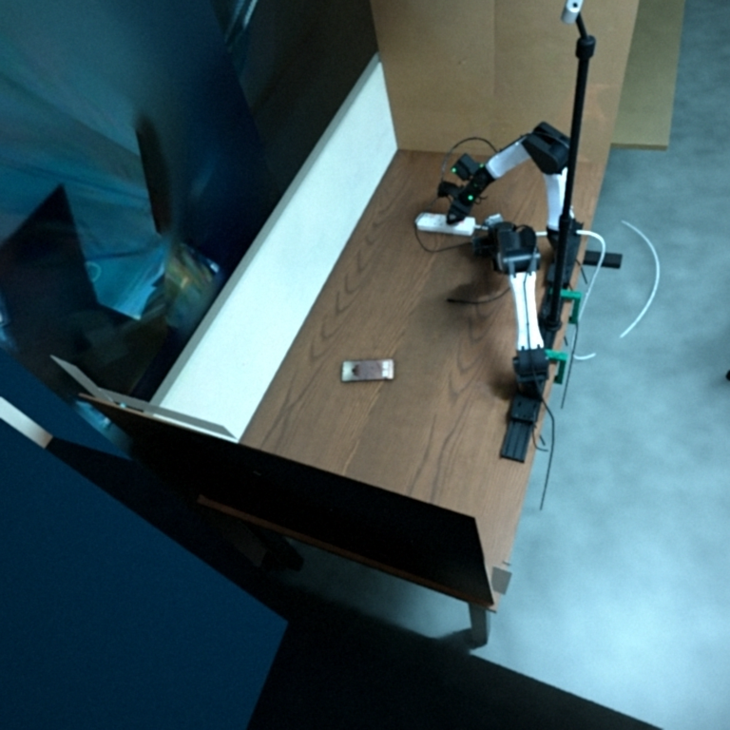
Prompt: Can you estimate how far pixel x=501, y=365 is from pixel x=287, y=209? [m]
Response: 0.79 m.

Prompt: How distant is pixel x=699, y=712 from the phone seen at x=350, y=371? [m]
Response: 1.47 m.

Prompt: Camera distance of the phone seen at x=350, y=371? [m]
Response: 1.73 m.

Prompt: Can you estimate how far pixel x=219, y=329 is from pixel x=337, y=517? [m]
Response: 0.63 m.

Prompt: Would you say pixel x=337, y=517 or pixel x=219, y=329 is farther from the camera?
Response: Pixel x=219, y=329.

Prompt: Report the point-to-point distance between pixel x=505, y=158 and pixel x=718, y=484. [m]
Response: 1.44 m.

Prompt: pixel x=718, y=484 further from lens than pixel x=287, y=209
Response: Yes.

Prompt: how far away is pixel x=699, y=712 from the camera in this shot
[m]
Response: 1.70 m.

